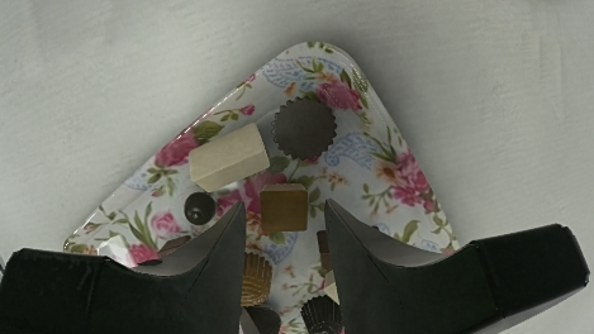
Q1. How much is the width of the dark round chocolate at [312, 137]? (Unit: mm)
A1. 29 millimetres

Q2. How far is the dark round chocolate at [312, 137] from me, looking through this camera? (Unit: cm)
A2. 14.0 centimetres

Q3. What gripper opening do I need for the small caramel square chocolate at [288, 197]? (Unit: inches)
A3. 0.9 inches

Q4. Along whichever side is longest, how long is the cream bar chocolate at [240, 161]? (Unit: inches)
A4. 1.4 inches

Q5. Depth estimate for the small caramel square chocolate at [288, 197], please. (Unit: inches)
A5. 5.8 inches

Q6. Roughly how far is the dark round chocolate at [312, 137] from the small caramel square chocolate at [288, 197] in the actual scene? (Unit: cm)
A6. 3.0 centimetres

